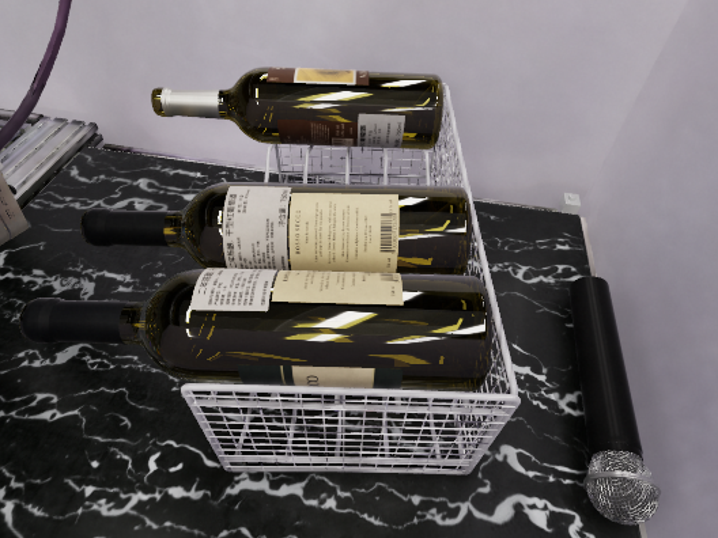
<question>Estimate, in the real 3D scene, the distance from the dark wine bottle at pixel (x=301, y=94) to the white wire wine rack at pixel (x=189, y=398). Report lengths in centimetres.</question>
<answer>30.1cm</answer>
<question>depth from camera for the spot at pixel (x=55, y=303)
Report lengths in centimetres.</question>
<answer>28.8cm</answer>
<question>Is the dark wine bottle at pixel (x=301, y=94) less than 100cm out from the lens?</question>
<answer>yes</answer>
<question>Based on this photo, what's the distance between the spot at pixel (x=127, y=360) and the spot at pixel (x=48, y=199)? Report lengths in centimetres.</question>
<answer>29.4cm</answer>
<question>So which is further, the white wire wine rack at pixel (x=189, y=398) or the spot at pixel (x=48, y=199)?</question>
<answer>the spot at pixel (x=48, y=199)</answer>
